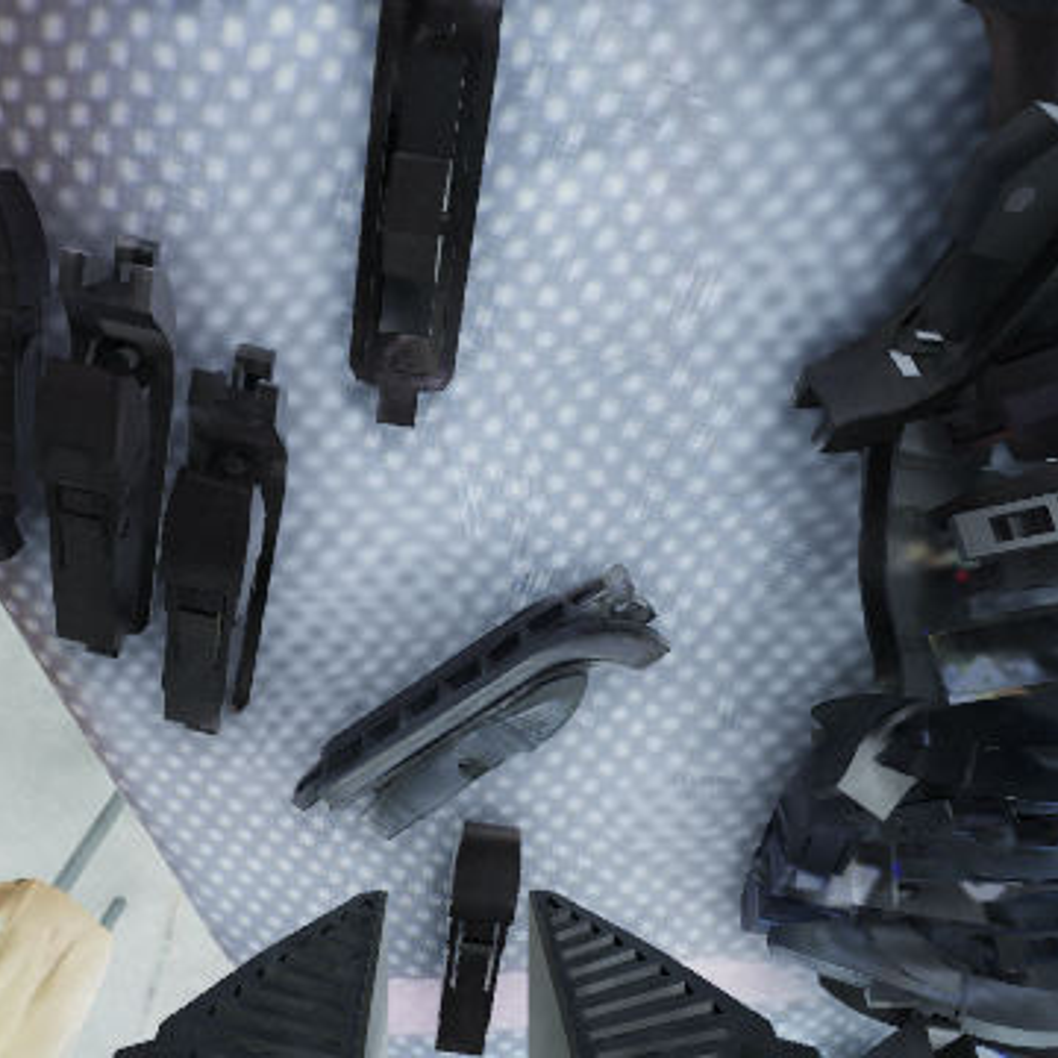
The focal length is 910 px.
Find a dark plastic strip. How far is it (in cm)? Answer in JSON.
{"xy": [580, 618], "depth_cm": 15.5}
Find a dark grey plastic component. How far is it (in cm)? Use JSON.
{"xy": [542, 706], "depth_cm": 16.0}
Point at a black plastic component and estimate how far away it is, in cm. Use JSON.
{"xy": [483, 924], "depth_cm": 18.7}
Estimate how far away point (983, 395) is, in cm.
12.6
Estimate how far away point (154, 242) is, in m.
0.14
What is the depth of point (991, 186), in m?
0.11
